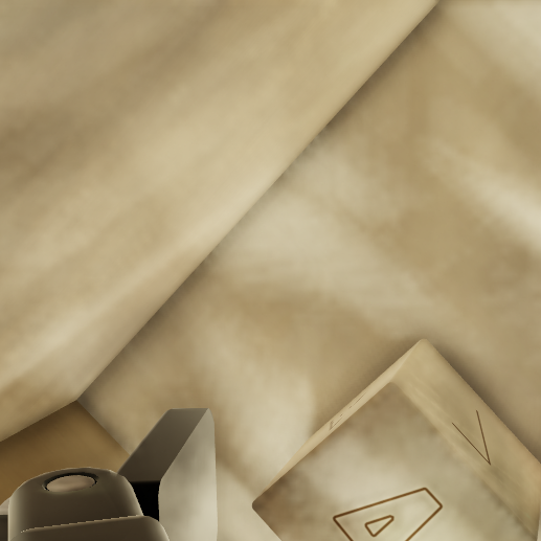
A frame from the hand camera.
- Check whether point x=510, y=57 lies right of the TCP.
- Yes.
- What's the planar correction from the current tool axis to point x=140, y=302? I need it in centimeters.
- To center point x=140, y=302 on the tool axis, the gripper moves 4.0 cm left and 2.4 cm up.
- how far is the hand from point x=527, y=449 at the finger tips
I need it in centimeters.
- The distance separating point x=527, y=449 from the fingertips is 2.9 cm.
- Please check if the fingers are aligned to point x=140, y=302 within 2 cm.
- No.
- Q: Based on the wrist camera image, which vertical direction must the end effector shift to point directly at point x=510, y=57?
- In the gripper's camera frame, the direction toward point x=510, y=57 is up.
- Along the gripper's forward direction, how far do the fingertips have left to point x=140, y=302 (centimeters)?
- The forward distance from the fingertips along the tool axis to point x=140, y=302 is 1.2 cm.
